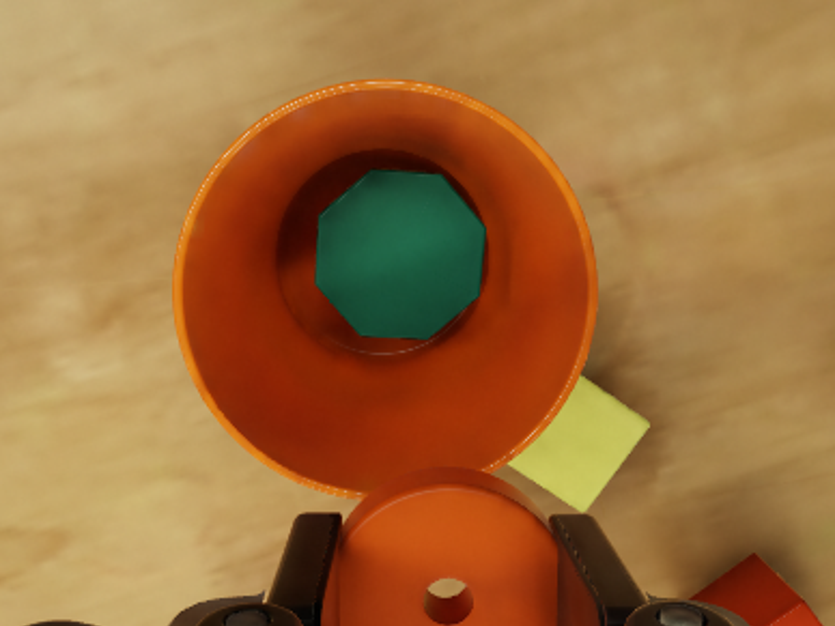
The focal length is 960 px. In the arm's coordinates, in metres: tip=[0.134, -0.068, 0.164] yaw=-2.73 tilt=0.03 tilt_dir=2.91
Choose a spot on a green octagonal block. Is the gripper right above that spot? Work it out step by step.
Green octagonal block: at (390, 224)
Going straight down, the gripper lands at: (415, 398)
Offset right in the image ≈ -0.008 m
Offset up in the image ≈ 0.050 m
Image right, in the arm's axes = (cos(yaw), sin(yaw)) = (cos(-2.73), sin(-2.73)) = (-0.916, -0.400)
Image up, in the arm's axes = (-sin(yaw), cos(yaw)) = (0.400, -0.916)
Move = offset right × image right + offset up × image up = -0.008 × (-0.916, -0.400) + 0.050 × (0.400, -0.916) = (0.027, -0.043) m
New position = tip + move = (0.134, -0.068) + (0.027, -0.043) = (0.161, -0.111) m
Length of the move = √(0.027² + (-0.043)²) = 0.051 m
Lined up (within 0.02 m)? 0.051 ≥ 0.02, so no
